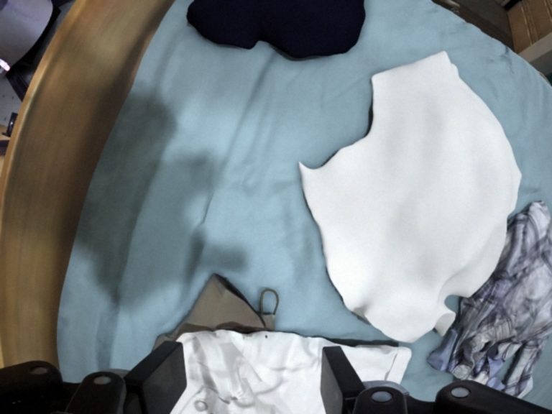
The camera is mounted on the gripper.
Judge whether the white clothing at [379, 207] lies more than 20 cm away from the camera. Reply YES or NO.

YES.

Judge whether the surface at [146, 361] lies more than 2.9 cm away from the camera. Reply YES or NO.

YES.

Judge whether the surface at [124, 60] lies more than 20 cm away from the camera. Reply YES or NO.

YES.

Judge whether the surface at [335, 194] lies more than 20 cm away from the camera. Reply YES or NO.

YES.

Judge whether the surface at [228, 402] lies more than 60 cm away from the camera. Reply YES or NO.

NO.

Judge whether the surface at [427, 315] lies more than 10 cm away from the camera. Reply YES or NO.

YES.

